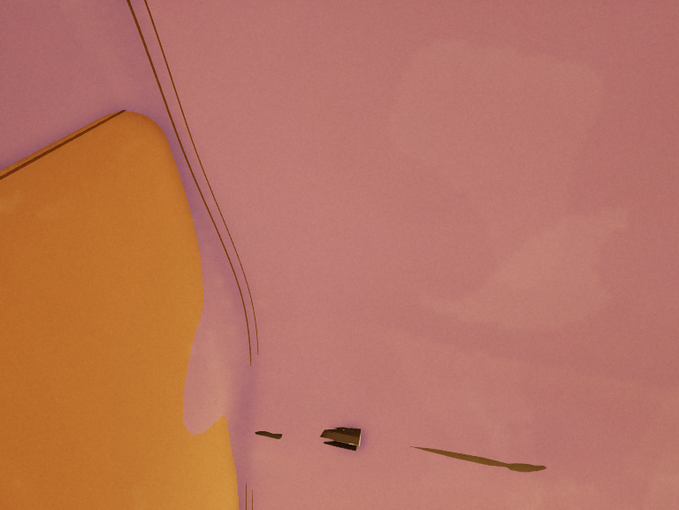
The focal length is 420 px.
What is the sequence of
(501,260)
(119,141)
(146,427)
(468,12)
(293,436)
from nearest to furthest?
(468,12), (119,141), (146,427), (501,260), (293,436)

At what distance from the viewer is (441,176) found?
0.196 meters

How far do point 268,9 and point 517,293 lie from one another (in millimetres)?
200

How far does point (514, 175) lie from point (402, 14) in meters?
0.089

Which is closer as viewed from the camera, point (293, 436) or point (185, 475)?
point (185, 475)

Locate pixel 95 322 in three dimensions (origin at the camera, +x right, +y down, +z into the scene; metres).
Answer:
(-0.091, 0.025, 0.156)

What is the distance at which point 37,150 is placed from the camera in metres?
0.128

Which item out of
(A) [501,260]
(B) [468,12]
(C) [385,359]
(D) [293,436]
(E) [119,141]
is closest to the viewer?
(B) [468,12]

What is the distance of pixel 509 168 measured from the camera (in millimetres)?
186

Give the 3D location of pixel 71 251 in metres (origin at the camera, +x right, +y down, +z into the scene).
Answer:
(-0.089, -0.001, 0.138)

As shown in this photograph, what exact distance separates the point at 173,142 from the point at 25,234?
0.086 m

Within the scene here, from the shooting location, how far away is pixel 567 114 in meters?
0.160

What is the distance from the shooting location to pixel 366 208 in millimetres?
221

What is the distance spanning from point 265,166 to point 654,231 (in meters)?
0.190

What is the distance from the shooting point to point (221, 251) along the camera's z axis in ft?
0.830

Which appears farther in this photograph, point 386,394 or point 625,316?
point 386,394

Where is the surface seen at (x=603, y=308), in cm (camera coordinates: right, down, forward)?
(15.6, 3.2, 24.6)

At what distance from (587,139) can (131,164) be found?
7.17 inches

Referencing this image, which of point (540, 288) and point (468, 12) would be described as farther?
point (540, 288)

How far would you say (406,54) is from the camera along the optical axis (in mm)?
149

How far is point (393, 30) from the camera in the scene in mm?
142

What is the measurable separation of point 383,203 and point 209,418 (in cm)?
18.9

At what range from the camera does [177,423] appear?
9.29 inches
